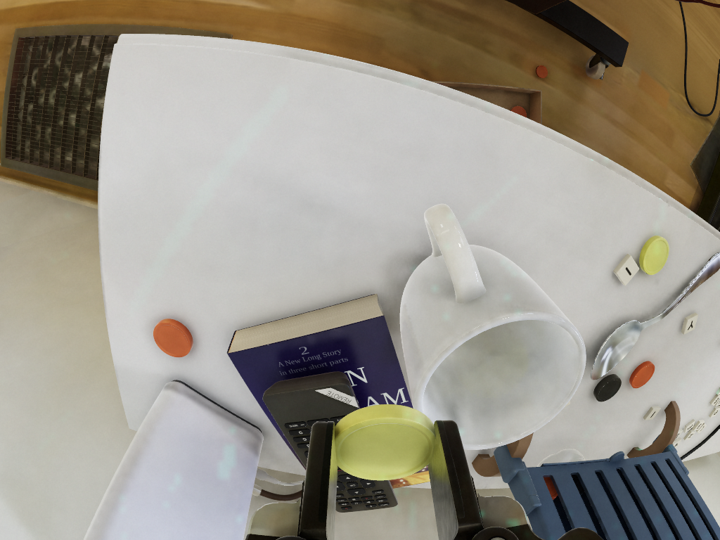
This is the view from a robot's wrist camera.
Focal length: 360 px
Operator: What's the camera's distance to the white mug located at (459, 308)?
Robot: Roughly 141 mm.
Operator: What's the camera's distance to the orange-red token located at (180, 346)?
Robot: Roughly 242 mm.
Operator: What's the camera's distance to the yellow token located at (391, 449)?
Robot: Roughly 98 mm.
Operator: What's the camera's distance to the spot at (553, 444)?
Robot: Roughly 316 mm.
